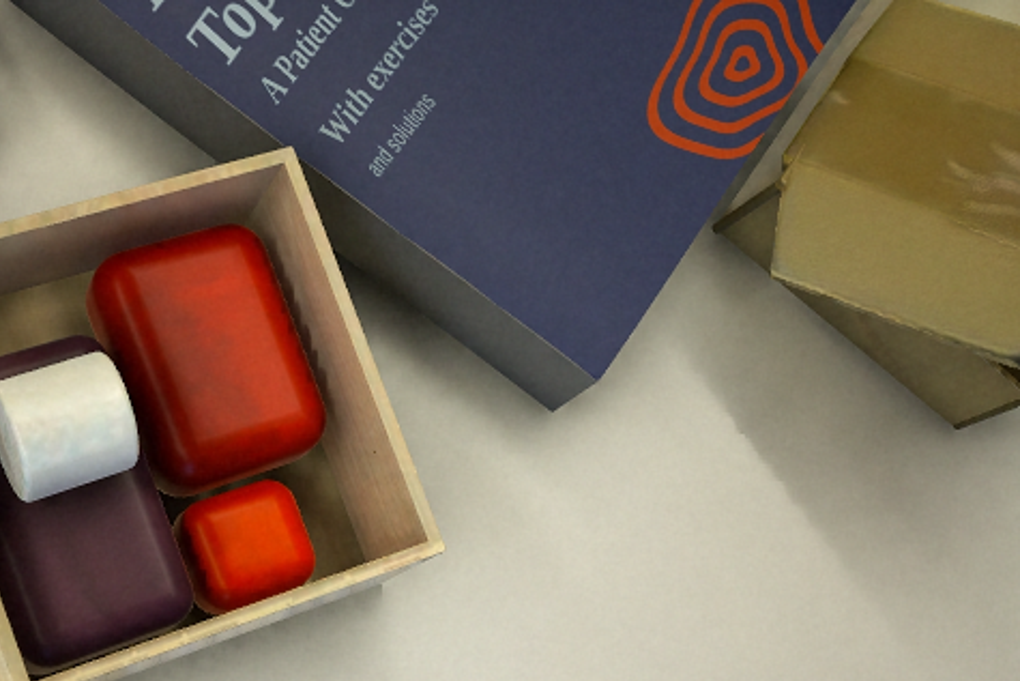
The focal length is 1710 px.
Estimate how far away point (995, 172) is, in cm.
55.6
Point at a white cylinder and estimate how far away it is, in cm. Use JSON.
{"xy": [91, 409], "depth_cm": 46.3}
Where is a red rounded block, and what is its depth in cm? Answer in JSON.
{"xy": [190, 387], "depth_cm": 50.8}
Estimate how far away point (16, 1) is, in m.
0.556
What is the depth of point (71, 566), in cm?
48.6
